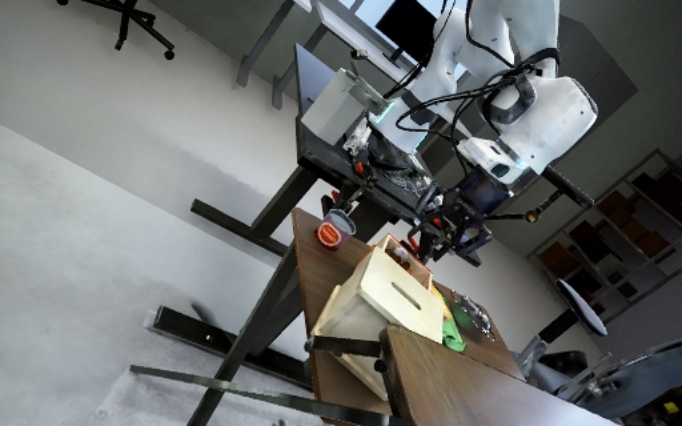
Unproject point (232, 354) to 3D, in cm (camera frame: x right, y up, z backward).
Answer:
(-20.4, -26.6, -83.7)

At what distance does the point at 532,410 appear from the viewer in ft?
2.03

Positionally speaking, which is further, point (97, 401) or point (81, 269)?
point (81, 269)

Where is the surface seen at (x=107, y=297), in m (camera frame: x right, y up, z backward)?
(-0.691, -0.250, -1.318)

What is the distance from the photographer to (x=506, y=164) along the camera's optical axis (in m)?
0.66

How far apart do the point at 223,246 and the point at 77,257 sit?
584 mm

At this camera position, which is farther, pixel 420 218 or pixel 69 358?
pixel 69 358

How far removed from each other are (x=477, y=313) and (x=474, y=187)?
0.42 meters

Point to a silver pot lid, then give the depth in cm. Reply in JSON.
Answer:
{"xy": [470, 308], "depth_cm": 102.6}

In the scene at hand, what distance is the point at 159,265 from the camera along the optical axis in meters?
1.54

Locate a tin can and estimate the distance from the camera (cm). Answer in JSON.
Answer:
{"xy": [335, 233], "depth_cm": 83.2}

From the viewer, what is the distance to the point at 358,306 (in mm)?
610

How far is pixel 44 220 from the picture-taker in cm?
137.4

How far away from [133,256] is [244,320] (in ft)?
1.44

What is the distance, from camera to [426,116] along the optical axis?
4.159 ft

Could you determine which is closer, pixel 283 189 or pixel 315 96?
pixel 315 96

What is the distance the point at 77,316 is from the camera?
1.22 m

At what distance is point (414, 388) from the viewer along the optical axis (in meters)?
0.47

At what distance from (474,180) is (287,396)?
1.410ft
